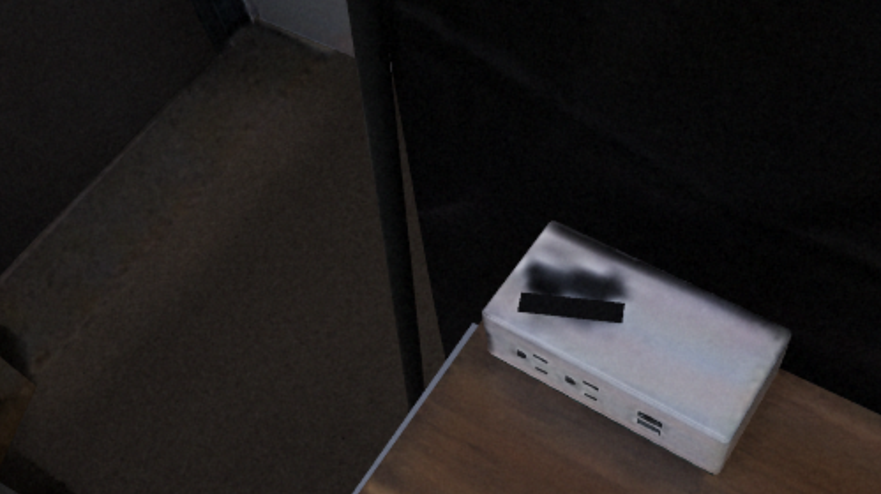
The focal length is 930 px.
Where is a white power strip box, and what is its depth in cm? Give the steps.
Location: (689, 396)
Endpoints: (512, 273), (757, 406)
Size in the image = √((757 − 512)² + (406 − 273)²) = 279 px
Real size ≈ 14.1 cm
Depth = focal length × real size / size in the image = 930 × 14.1 / 279 = 47.0 cm
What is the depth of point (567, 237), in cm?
50.1
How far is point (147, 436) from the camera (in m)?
1.516
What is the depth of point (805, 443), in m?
0.476
